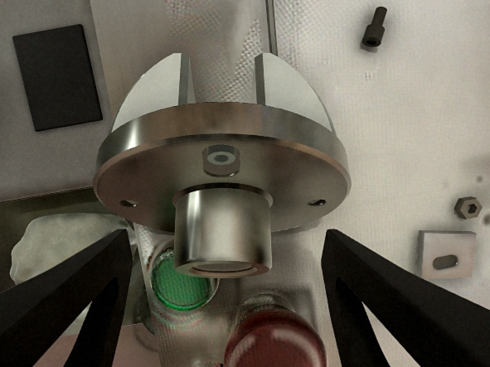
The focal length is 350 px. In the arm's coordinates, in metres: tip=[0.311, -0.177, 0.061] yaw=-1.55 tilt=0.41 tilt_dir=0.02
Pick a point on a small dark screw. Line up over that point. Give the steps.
Small dark screw: at (375, 27)
Spot straight below the gripper: (226, 236)
Gap right in the image ~ 0.059 m
Gap up in the image ~ 0.078 m
Image right, in the arm's axes = (cos(yaw), sin(yaw)) = (cos(-1.55), sin(-1.55)) = (0.021, -1.000)
Image up, in the arm's axes = (-sin(yaw), cos(yaw)) = (1.000, 0.021)
Move = gap right * image right + gap up * image up = 0.059 * (0.021, -1.000) + 0.078 * (1.000, 0.021) = (0.079, -0.057) m
Goal = tip + move = (0.311, -0.177) + (0.079, -0.057) = (0.390, -0.234) m
Distance to move = sqrt(0.079**2 + (-0.057)**2) = 0.097 m
Lined up to begin with (within 0.02 m)? 0.097 >= 0.02, so no
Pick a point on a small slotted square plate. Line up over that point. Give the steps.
Small slotted square plate: at (434, 248)
Spot straight below the gripper: (226, 236)
Gap right in the image ~ 0.091 m
Gap up in the image ~ -0.014 m
Image right, in the arm's axes = (cos(yaw), sin(yaw)) = (cos(-1.55), sin(-1.55)) = (0.021, -1.000)
Image up, in the arm's axes = (-sin(yaw), cos(yaw)) = (1.000, 0.021)
Move = gap right * image right + gap up * image up = 0.091 * (0.021, -1.000) + (-0.014) * (1.000, 0.021) = (-0.012, -0.091) m
Goal = tip + move = (0.311, -0.177) + (-0.012, -0.091) = (0.299, -0.268) m
Distance to move = sqrt((-0.012)**2 + (-0.091)**2) = 0.092 m
Lined up to begin with (within 0.02 m)? 0.092 >= 0.02, so no
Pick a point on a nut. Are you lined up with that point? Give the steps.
Nut: at (473, 210)
Spot straight below the gripper: (226, 236)
Gap right in the image ~ 0.108 m
Gap up in the image ~ 0.003 m
Image right, in the arm's axes = (cos(yaw), sin(yaw)) = (cos(-1.55), sin(-1.55)) = (0.021, -1.000)
Image up, in the arm's axes = (-sin(yaw), cos(yaw)) = (1.000, 0.021)
Move = gap right * image right + gap up * image up = 0.108 * (0.021, -1.000) + 0.003 * (1.000, 0.021) = (0.005, -0.108) m
Goal = tip + move = (0.311, -0.177) + (0.005, -0.108) = (0.316, -0.285) m
Distance to move = sqrt(0.005**2 + (-0.108)**2) = 0.108 m
Lined up (within 0.02 m)? 0.108 >= 0.02, so no
